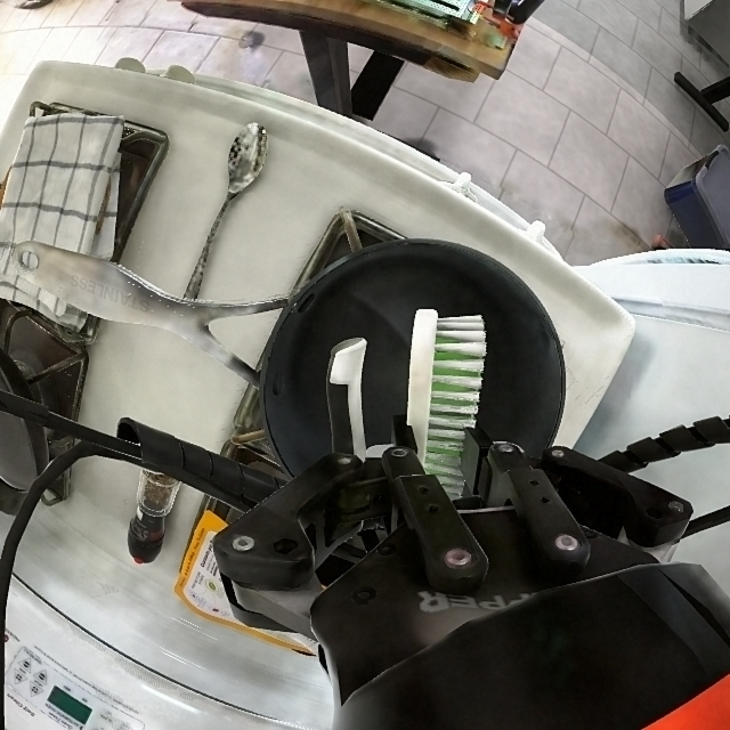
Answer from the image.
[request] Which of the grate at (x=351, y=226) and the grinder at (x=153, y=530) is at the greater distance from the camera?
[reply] As for the grate at (x=351, y=226) and the grinder at (x=153, y=530), the farther away is the grinder.
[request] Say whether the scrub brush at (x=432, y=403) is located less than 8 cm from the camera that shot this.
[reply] No.
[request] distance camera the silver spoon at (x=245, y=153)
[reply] The silver spoon at (x=245, y=153) sits 26.2 cm from the camera.
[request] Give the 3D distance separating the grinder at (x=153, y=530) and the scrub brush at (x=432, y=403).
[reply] The grinder at (x=153, y=530) and the scrub brush at (x=432, y=403) are 31.9 cm apart.
